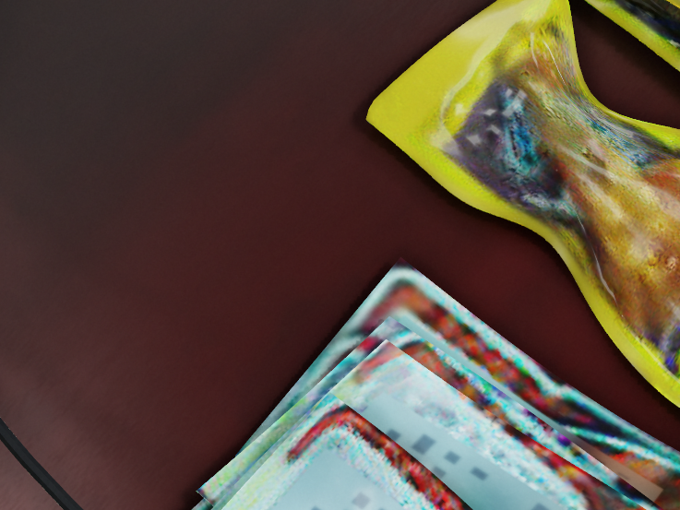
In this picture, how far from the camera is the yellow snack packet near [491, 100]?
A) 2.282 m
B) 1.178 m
B
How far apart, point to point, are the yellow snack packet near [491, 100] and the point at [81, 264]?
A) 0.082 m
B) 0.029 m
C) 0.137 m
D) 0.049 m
C
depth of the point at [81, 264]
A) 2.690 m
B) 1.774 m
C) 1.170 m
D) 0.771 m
C
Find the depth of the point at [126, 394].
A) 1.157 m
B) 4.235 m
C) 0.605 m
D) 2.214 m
A
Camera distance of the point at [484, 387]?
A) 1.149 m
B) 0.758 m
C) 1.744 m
A
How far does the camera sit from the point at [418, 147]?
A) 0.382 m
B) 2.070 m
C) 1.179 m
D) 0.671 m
C
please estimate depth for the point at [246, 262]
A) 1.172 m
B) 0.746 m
A
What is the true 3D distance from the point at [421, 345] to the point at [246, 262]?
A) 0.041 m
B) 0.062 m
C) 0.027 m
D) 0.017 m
B
